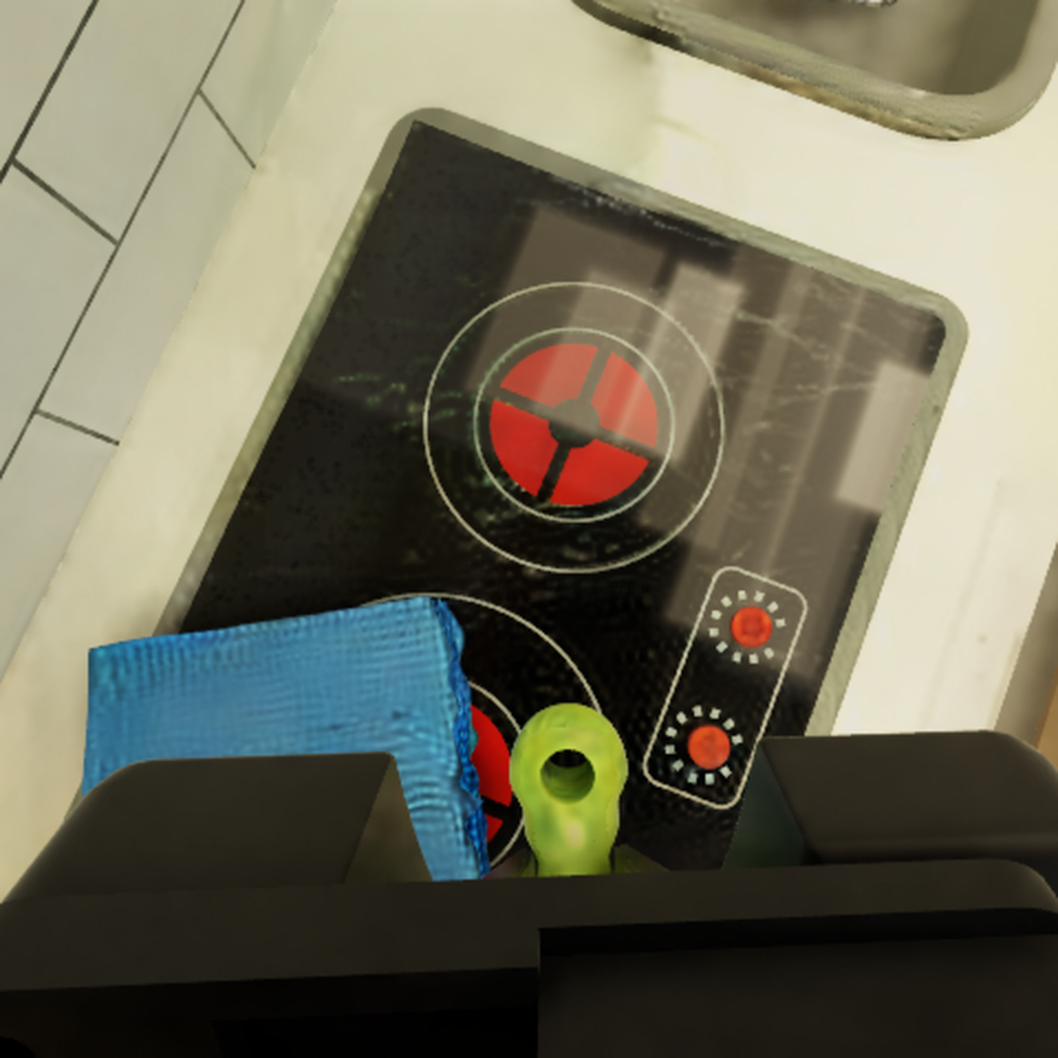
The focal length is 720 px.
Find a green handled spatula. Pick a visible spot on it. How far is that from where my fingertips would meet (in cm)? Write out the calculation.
Where the fingertips would meet: at (570, 864), depth ≈ 15.1 cm
Green handled spatula: at (563, 834), depth ≈ 13.4 cm
Forward = object depth - fingertip depth = 13.4 - 15.1 = -1.7 cm
Right of the fingertips ≈ -0.1 cm
Down from the fingertips ≈ -1.4 cm
Straight-line distance = √(forward² + right² + down²) = √((-1.7)² + (-0.1)² + (-1.4)²) = 2.2 cm
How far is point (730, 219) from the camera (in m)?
0.229
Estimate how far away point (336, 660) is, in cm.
20.3
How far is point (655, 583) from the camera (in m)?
0.215
